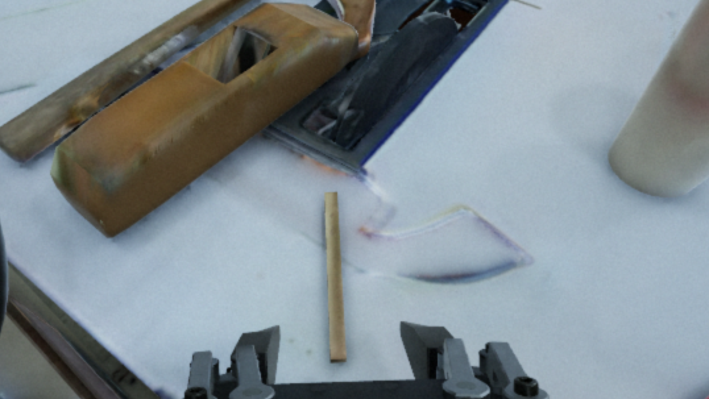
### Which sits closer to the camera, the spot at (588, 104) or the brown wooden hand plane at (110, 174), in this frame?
the brown wooden hand plane at (110, 174)

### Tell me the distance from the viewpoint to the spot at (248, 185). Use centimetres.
around 32.4 centimetres

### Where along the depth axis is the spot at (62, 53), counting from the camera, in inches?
around 15.8 inches

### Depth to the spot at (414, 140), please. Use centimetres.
around 35.4 centimetres

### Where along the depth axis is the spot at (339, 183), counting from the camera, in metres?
around 0.328 metres

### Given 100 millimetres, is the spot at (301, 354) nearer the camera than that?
no

